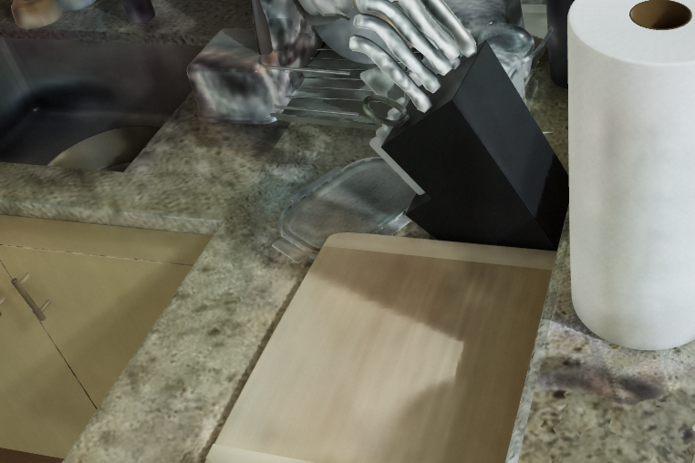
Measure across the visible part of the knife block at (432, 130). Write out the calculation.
Real span ≈ 17.3 cm
Edge pixels: (384, 160), (512, 82)
Apparent span = √((512 − 384)² + (160 − 82)²) = 150 px
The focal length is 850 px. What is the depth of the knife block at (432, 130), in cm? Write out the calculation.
Depth = focal length × real span ÷ apparent span = 850 × 17.3 ÷ 150 = 98.0 cm
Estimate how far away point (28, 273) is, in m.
1.344
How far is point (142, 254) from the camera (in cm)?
124.4
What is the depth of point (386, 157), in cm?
99.0
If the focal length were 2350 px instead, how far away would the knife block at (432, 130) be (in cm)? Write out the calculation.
Depth = focal length × real span ÷ apparent span = 2350 × 17.3 ÷ 150 = 271.0 cm
